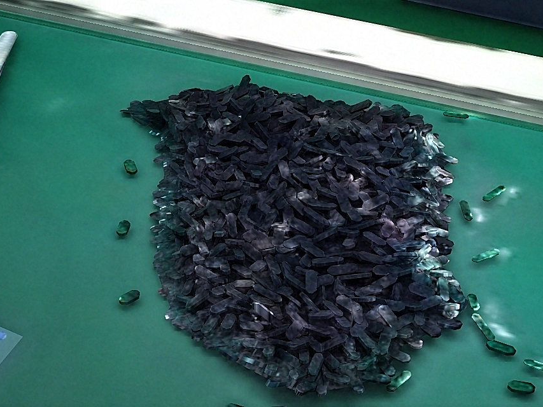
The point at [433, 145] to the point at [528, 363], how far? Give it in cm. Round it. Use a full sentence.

Going straight from the point at [433, 145] to the point at [528, 363] covers 11cm.

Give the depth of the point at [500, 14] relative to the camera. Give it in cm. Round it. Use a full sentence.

The point at [500, 14] sits 54cm from the camera.

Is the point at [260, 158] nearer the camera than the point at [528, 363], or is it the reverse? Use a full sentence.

Of the point at [260, 158] and the point at [528, 363], the shallower in depth is the point at [528, 363].

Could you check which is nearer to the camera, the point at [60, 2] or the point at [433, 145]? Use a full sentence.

Of the point at [60, 2] and the point at [433, 145], the one in front from the camera's view is the point at [433, 145].

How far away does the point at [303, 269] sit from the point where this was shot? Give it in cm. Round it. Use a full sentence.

The z-distance from the camera to the point at [303, 269] is 37cm.

